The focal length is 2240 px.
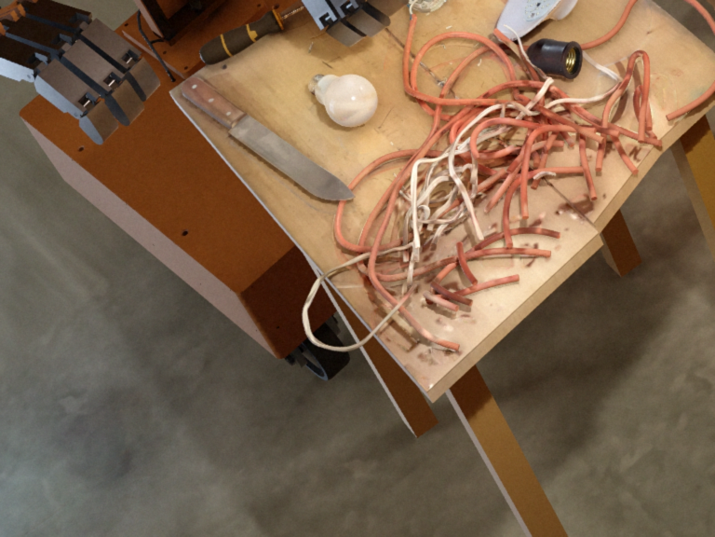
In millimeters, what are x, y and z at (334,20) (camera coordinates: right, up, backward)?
(-26, 277, -2507)

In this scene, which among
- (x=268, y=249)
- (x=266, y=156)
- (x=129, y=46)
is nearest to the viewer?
(x=129, y=46)

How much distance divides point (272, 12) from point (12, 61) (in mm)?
447

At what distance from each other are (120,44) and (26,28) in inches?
3.96

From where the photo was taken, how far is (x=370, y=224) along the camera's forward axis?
2.439 metres

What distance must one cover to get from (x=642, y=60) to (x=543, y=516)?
0.561 meters

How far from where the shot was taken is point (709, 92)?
237.1 centimetres

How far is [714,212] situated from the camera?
2561 millimetres

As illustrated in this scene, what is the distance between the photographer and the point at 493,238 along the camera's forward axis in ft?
7.749

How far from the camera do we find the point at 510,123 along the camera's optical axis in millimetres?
2388

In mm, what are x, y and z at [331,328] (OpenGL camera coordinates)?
(-37, -87, -3258)

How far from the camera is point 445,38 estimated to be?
255.5 cm

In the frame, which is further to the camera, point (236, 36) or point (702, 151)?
point (236, 36)

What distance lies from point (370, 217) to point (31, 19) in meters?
0.423

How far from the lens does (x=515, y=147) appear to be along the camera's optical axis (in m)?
2.428

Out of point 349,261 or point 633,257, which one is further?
point 633,257

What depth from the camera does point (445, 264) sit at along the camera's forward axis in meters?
2.359
